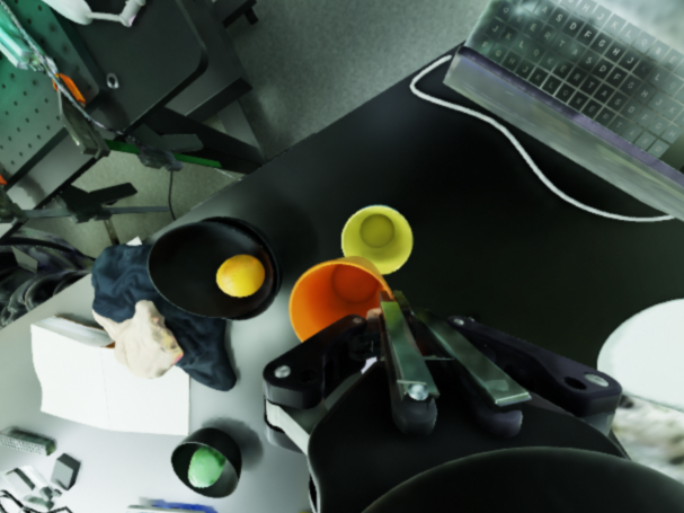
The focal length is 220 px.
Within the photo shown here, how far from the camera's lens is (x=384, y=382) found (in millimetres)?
78

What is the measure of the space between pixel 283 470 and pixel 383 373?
2.192 ft

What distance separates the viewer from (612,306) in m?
0.319

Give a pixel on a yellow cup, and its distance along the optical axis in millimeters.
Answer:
(380, 228), 308 millimeters

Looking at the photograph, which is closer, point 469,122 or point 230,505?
point 469,122

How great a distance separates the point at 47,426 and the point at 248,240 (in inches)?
35.57

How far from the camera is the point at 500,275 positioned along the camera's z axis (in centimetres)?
33.3

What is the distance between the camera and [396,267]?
0.782 feet

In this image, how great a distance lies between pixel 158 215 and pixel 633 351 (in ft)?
5.858

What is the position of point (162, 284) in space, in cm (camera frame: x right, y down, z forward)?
(-26.1, 4.1, 31.8)

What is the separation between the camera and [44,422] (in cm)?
63.0

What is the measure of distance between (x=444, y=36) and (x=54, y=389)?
1.616 m

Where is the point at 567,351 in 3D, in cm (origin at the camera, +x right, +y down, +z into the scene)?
(36.6, 15.3, 34.7)

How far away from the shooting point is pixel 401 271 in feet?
1.166

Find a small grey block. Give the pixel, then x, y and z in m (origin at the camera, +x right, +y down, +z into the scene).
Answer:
[63,475], at (-0.823, 0.646, 0.653)

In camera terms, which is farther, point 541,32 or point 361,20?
point 361,20

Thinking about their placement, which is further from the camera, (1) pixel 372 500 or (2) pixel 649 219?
(2) pixel 649 219

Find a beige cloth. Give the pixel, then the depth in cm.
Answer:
(150,360), 35.9 cm

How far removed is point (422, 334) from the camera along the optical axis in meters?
0.104

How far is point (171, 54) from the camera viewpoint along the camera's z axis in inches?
11.01
